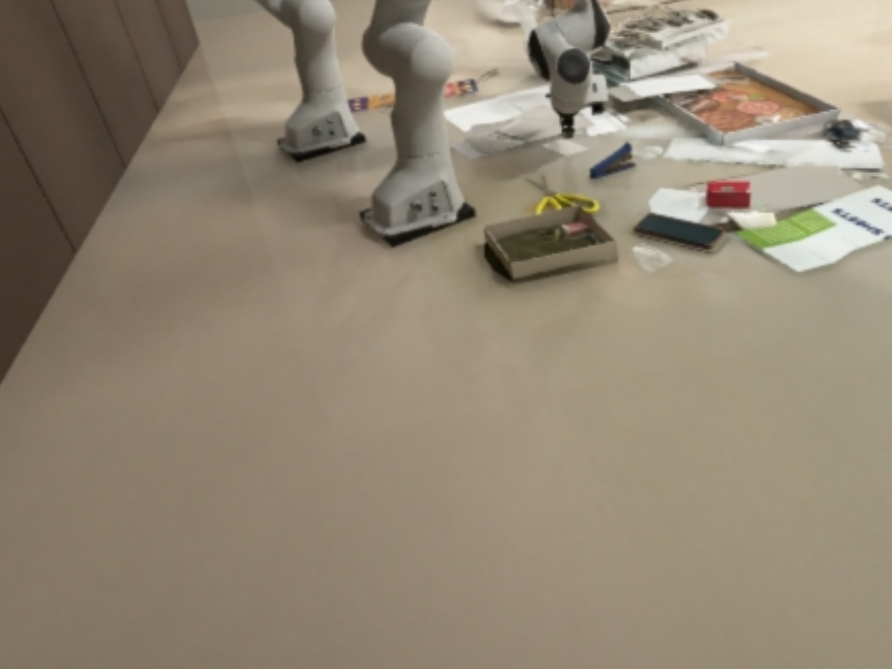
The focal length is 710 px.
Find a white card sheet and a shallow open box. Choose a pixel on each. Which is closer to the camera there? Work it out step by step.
White card sheet: pixel (465, 118), depth ≈ 206.0 cm
Shallow open box: pixel (566, 254), depth ≈ 131.1 cm
Comparison: 131.1 < 206.0
Closer: shallow open box
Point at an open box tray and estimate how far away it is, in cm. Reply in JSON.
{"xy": [738, 108], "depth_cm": 189.6}
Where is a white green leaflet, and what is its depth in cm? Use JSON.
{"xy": [815, 242], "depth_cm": 131.7}
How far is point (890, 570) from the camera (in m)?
0.777
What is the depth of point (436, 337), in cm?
121.2
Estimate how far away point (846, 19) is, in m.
2.485
